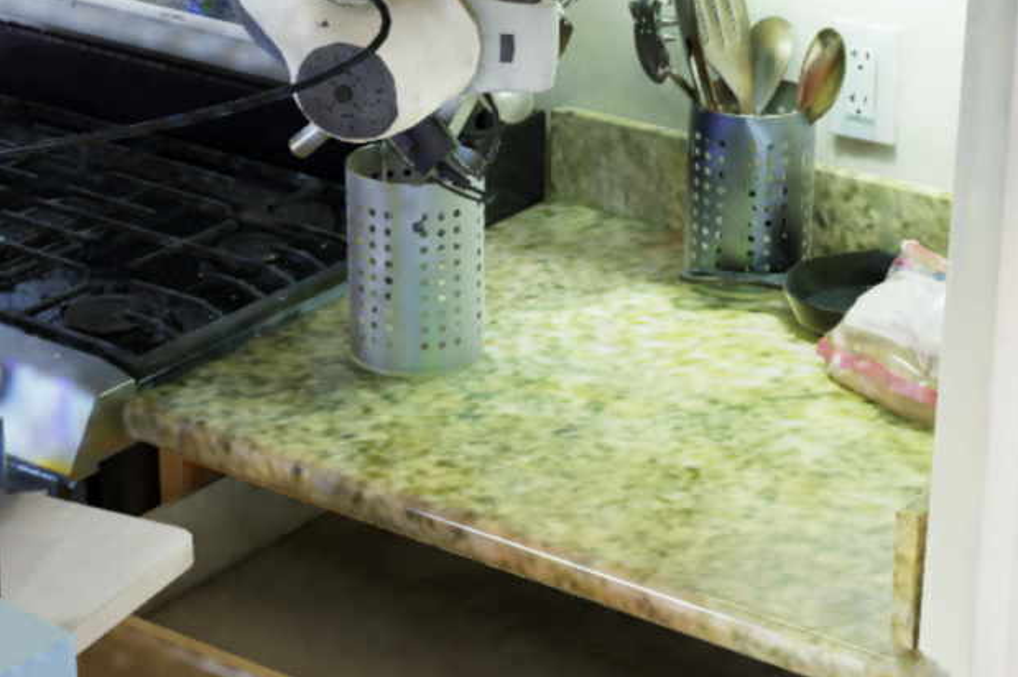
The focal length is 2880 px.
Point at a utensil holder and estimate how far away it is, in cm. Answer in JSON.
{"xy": [721, 196], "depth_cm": 267.0}
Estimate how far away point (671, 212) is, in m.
2.864
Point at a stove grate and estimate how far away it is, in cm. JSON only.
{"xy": [143, 363], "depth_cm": 251.1}
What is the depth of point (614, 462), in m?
2.379
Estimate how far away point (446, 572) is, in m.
2.558
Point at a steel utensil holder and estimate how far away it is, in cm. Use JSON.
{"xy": [423, 331], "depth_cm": 263.0}
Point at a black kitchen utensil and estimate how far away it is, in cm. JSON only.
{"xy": [647, 40], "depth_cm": 267.0}
